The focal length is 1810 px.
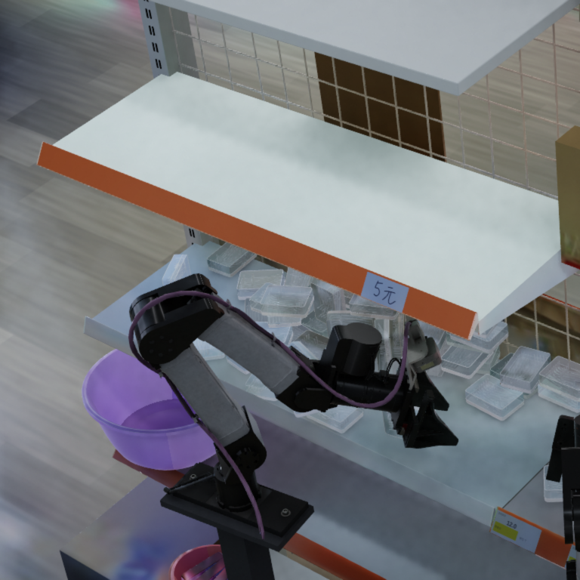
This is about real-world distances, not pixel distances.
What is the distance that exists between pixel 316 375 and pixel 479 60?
0.570m

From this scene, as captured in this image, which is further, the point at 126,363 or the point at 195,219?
the point at 126,363

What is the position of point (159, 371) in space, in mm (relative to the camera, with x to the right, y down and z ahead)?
(-188, 118, 2606)

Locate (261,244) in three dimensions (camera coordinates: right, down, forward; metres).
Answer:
(-0.043, -0.069, 2.734)

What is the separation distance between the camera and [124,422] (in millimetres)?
3447

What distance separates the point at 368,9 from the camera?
247.4cm

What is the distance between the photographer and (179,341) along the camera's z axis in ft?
8.346

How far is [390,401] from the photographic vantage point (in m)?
2.705

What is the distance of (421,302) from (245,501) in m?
0.447

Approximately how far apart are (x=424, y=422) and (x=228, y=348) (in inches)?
13.03

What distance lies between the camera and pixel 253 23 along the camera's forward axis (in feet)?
8.179

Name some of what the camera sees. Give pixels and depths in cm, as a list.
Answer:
- floss pick box (497,405): 288.6 cm

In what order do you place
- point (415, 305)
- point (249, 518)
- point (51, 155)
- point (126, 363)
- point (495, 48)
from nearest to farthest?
point (495, 48) < point (415, 305) < point (249, 518) < point (51, 155) < point (126, 363)

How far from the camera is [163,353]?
2.549 metres

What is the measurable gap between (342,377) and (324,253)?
0.189 metres

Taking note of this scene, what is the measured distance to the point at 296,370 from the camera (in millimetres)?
2639

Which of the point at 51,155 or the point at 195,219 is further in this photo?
the point at 51,155

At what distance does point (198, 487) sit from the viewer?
281.9 centimetres
